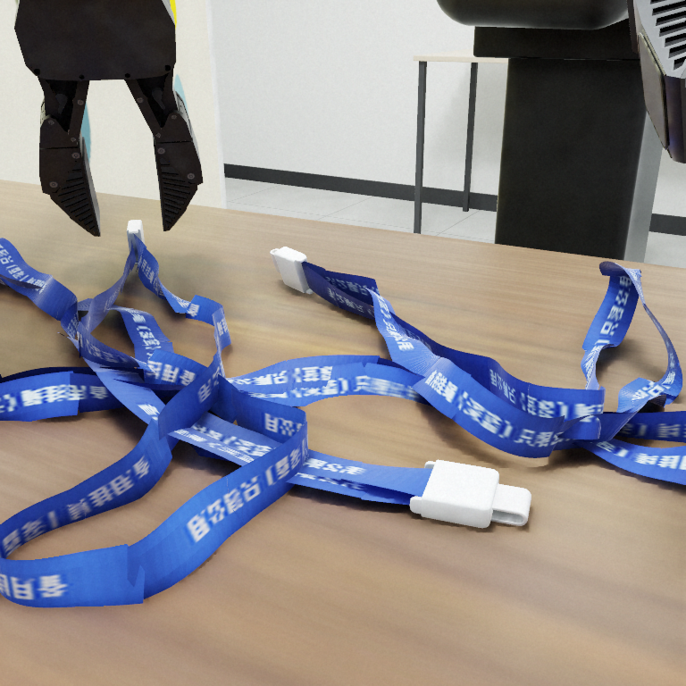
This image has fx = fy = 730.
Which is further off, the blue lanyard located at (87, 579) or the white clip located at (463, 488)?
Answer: The white clip, I'd say.
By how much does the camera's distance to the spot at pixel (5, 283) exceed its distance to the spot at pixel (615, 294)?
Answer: 91 mm behind.
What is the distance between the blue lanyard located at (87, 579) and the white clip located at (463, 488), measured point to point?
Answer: 128 mm or so.
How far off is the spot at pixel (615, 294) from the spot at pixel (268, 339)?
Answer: About 190 mm apart.
